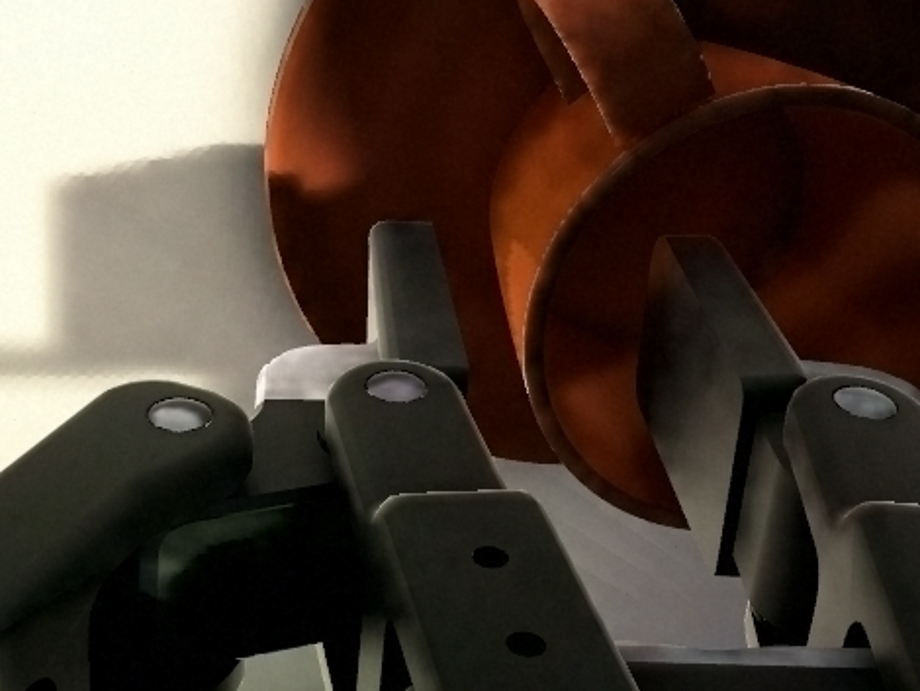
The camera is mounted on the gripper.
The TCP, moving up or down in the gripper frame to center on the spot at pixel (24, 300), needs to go 0.018 m down.
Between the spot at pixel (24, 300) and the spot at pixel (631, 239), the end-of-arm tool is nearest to the spot at pixel (631, 239).
